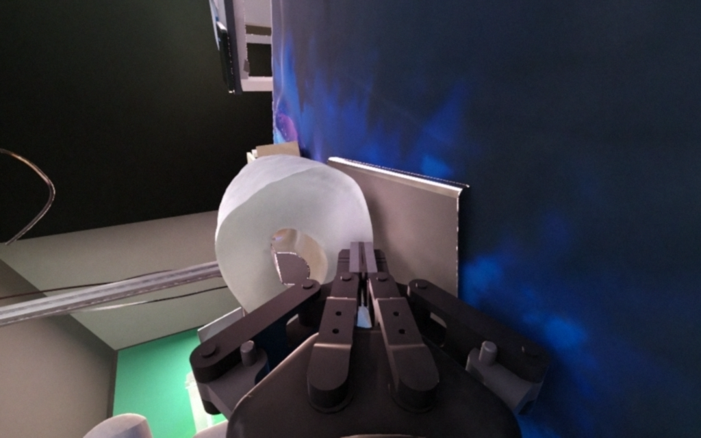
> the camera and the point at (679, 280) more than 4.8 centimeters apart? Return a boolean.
true
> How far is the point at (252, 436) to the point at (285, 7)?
Looks like 40.6 centimeters.
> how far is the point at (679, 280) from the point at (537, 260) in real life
They're about 3.8 centimeters apart.
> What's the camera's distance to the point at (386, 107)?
About 18.4 centimeters.
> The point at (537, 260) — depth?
About 10.9 centimeters from the camera.
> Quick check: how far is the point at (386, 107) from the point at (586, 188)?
About 12.3 centimeters, straight-line.
